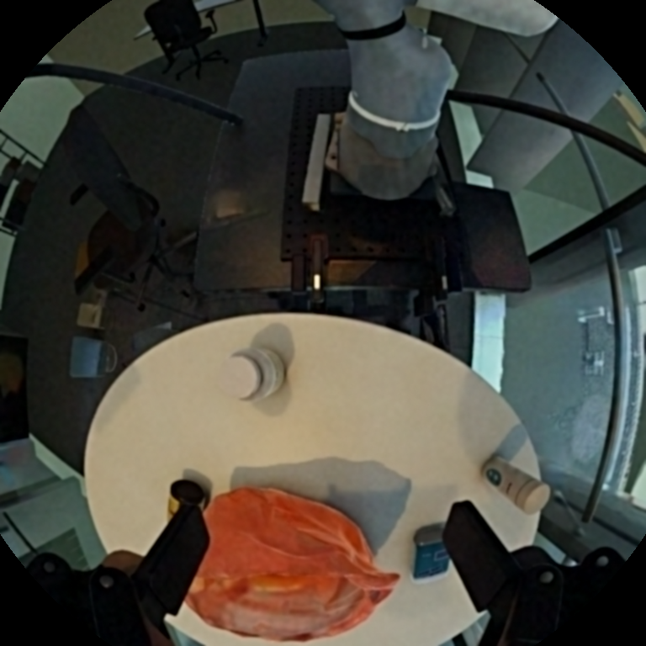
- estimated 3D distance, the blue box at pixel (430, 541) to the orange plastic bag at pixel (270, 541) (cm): 22.0
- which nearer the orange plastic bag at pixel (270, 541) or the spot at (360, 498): orange plastic bag at pixel (270, 541)
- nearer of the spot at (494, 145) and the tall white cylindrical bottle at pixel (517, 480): tall white cylindrical bottle at pixel (517, 480)
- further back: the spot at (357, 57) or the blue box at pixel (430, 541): blue box at pixel (430, 541)
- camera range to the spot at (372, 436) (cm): 31.5
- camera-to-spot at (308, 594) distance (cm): 24.9
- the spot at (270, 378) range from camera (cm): 26.3
